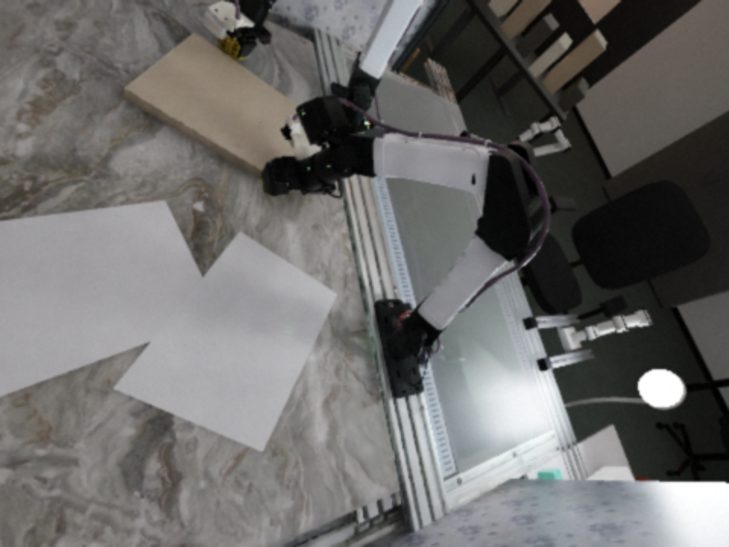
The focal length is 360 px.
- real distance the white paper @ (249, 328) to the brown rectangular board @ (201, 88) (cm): 47.2
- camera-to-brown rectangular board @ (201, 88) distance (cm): 71.6
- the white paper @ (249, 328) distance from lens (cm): 60.0
